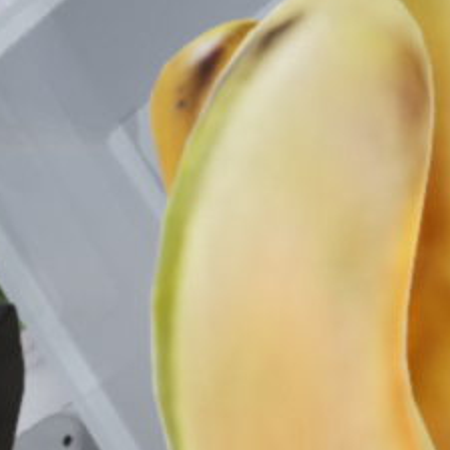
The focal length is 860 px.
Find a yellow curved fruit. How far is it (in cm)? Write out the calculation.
Position in the image: (298, 376)
Opposite edges: (150, 318), (409, 294)
Size in the image = √((409 − 150)² + (318 − 294)²) = 260 px
True size ≈ 4.5 cm
Depth = focal length × true size / size in the image = 860 × 4.5 / 260 = 14.9 cm
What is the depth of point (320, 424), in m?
0.142
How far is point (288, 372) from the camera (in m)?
0.141
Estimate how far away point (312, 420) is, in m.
0.142
